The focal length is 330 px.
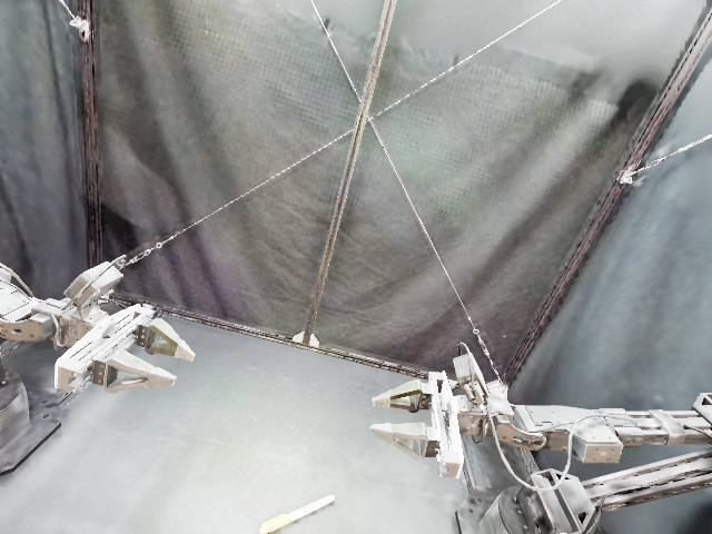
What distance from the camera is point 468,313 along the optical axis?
91.8cm

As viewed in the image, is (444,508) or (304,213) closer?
(444,508)

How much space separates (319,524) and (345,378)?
1.186ft

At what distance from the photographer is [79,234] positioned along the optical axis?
2.733 feet

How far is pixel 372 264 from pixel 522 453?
60.0 cm

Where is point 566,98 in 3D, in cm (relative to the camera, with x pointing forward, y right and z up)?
(70.3, 44.6, 35.7)

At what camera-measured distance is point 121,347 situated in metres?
0.472

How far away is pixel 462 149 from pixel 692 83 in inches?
17.57

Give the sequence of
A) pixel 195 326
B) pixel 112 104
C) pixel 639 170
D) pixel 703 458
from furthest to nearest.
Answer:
pixel 195 326, pixel 112 104, pixel 639 170, pixel 703 458

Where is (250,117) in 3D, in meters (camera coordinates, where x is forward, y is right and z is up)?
(0.748, -0.237, 0.337)

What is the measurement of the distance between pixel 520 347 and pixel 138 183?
1097 millimetres

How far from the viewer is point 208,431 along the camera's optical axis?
666mm

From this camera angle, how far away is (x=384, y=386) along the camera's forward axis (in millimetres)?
915

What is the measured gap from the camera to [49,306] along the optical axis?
0.436 metres

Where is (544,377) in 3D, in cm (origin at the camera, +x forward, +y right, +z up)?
(84.6, 48.0, -28.2)

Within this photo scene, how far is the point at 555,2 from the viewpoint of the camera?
0.644 metres

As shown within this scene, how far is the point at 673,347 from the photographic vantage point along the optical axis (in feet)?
1.916

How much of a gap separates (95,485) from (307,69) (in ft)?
2.790

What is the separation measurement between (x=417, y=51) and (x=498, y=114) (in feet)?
0.713

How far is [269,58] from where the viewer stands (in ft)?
2.301

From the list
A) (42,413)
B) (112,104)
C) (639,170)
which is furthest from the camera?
(112,104)

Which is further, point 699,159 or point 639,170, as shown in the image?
point 639,170

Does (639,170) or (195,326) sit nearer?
(639,170)
